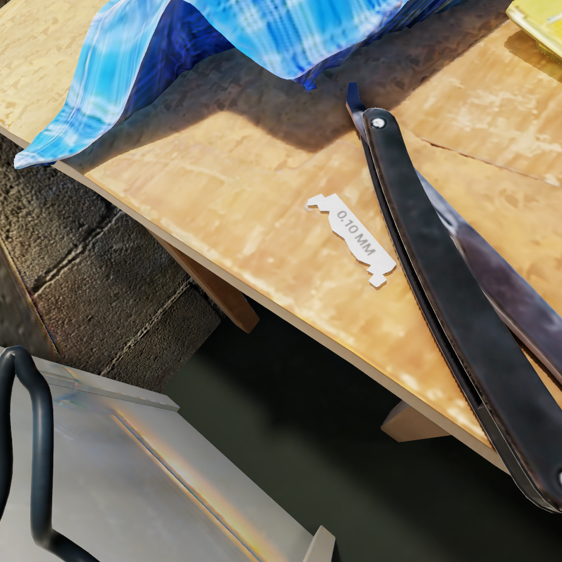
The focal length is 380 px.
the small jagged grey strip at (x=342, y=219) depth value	143mm.
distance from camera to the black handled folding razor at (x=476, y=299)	112mm.
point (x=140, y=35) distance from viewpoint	154mm.
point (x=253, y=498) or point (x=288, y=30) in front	Point (x=288, y=30).
